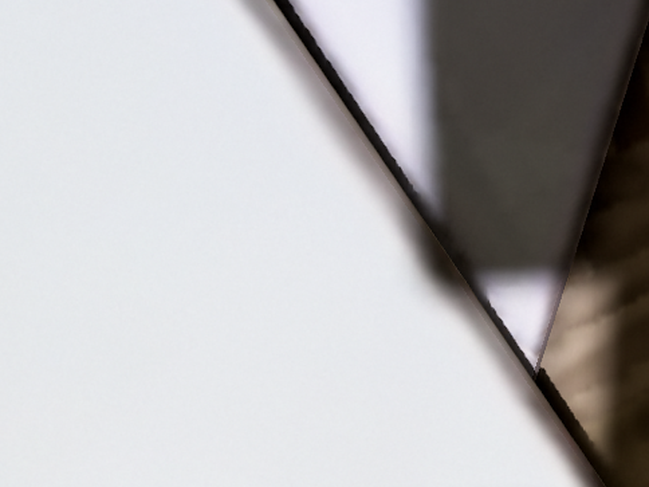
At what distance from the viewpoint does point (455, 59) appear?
0.360ft

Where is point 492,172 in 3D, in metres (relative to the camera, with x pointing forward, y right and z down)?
(0.112, 0.016, -0.007)

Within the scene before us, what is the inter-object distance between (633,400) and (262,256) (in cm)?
4.3

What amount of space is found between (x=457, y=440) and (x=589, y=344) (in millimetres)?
18

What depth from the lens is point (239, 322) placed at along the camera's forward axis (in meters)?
0.108

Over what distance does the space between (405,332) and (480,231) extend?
0.50 inches

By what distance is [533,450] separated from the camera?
112 mm

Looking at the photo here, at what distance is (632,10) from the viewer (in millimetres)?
110

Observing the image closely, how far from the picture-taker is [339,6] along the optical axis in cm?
10.8

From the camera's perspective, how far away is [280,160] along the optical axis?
4.12 inches

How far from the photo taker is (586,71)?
111mm

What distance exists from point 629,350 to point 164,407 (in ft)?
0.157

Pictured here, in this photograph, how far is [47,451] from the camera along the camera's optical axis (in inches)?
4.31

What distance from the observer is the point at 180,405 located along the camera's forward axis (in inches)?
4.29

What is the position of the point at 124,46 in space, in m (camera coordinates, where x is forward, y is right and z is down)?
(0.102, -0.018, -0.018)

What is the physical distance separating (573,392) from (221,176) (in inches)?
1.72

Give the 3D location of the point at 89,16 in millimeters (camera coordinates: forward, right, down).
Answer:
(101, -21, -20)
